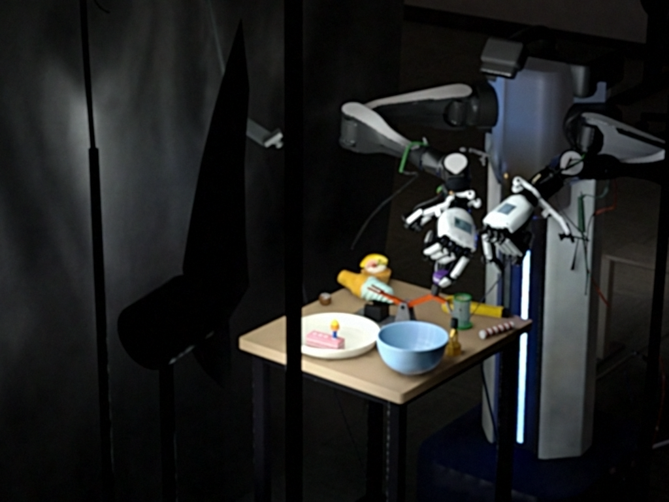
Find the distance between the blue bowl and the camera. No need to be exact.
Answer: 3.6 meters
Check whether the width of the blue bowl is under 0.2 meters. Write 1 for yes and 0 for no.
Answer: 1
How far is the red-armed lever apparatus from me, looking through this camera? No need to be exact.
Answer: 3.7 meters
